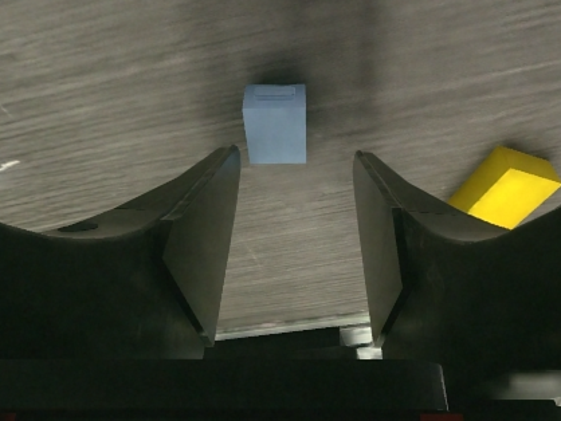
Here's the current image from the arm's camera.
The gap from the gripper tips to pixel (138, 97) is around 5.7 cm.
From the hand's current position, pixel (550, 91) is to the right.
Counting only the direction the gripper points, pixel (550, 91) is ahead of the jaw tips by 1.8 cm.
